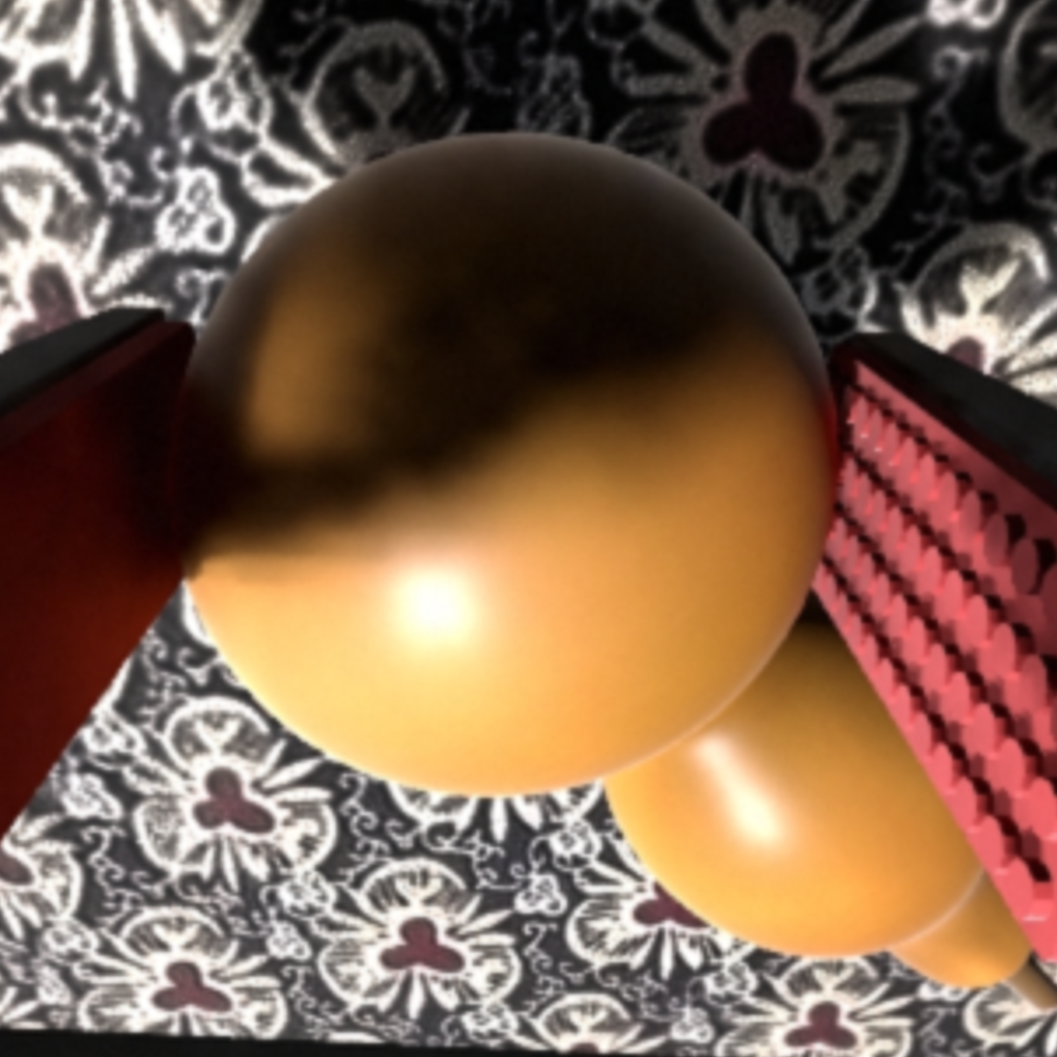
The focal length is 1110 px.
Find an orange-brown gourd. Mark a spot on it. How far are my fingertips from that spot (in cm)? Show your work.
Where the fingertips would meet: pixel (503, 438), depth ≈ 10.7 cm
Orange-brown gourd: pixel (421, 372), depth ≈ 7.2 cm
Forward = object depth - fingertip depth = 7.2 - 10.7 = -3.5 cm
Right of the fingertips ≈ -0.6 cm
Down from the fingertips ≈ 0.1 cm
Straight-line distance = sqrt(forward^2 + right^2 + down^2) = sqrt((-3.5)^2 + (-0.6)^2 + 0.1^2) = 3.6 cm
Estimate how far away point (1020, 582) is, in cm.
6.0
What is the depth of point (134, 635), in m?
0.087
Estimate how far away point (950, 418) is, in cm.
7.6
